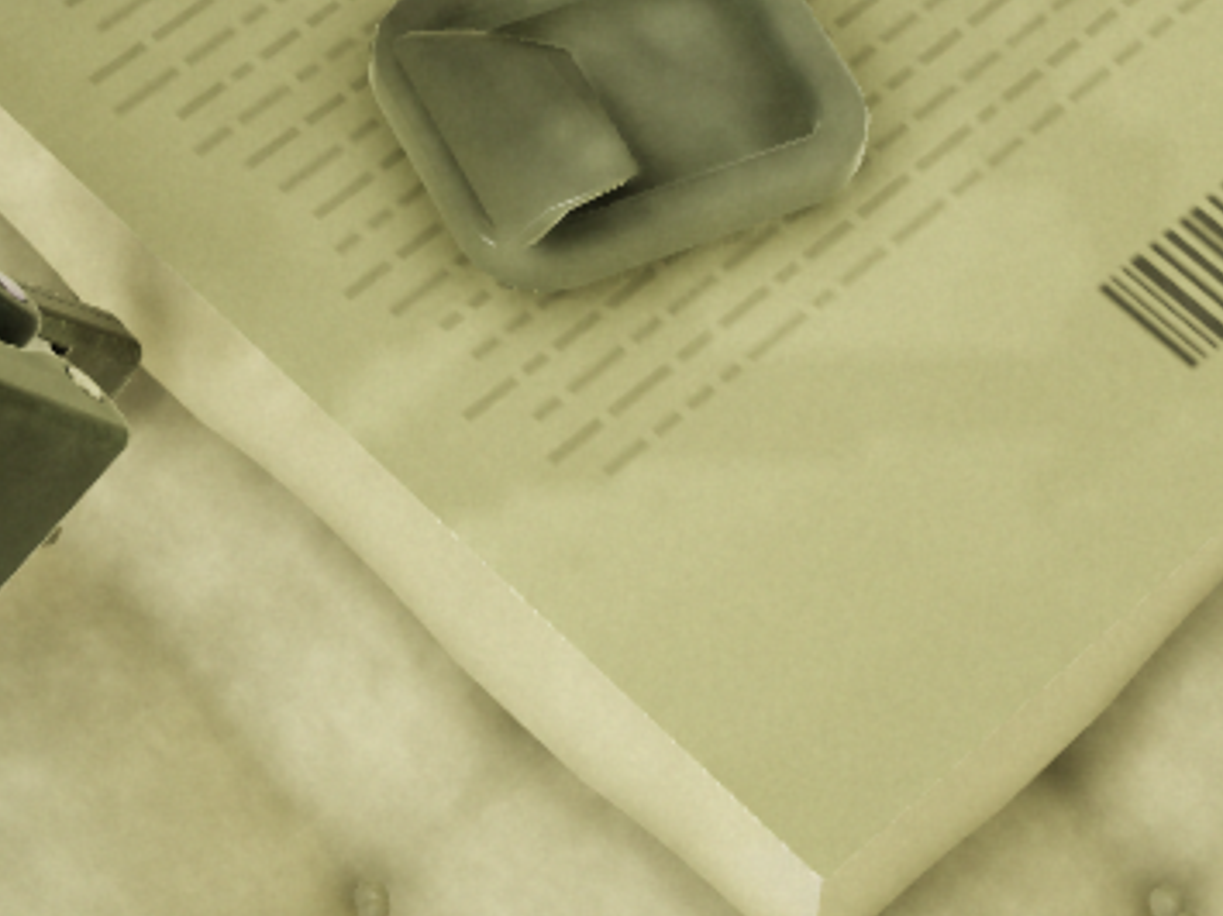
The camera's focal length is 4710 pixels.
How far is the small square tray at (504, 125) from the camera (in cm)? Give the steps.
Real span ~ 5.3 cm
Edge pixels: (413, 166), (819, 25)
Apparent span = sqrt((819 - 413)**2 + (166 - 25)**2) = 430 px
Distance = focal length * real span / apparent span = 4710 * 5.3 / 430 = 58.1 cm
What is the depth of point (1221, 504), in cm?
53.7
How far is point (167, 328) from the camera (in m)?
0.566
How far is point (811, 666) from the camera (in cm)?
52.1
